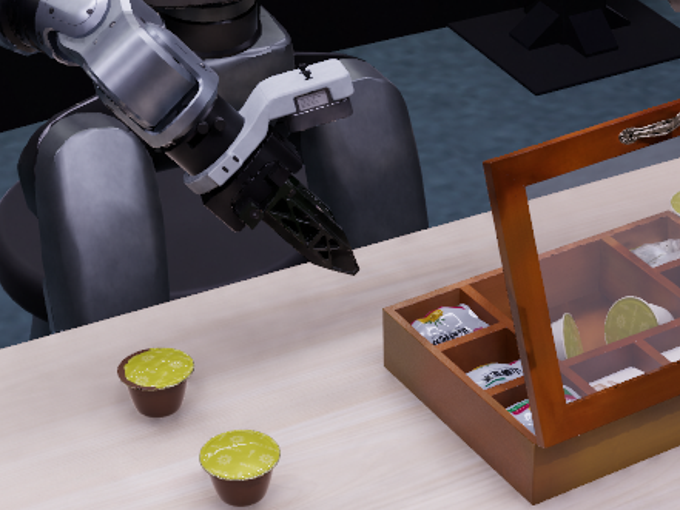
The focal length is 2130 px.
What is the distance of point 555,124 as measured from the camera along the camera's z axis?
315.8 cm

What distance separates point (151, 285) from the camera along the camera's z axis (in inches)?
66.57

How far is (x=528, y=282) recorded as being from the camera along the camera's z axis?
1.352m

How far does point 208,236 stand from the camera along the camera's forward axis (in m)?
2.084

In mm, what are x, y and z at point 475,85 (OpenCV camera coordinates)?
(208, -260, 3268)

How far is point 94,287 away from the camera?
1673mm

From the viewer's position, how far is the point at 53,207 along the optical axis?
5.504 ft

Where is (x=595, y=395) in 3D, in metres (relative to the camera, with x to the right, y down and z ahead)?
(0.167, 0.092, 1.386)

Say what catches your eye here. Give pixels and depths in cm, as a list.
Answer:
- green topped capsule (249, 476): 138.7 cm

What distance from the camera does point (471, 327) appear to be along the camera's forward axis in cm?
151.8

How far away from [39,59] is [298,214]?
188.3 cm

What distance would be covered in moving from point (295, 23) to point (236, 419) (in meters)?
1.879

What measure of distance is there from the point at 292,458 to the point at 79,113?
40.4 cm

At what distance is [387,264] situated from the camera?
1669mm
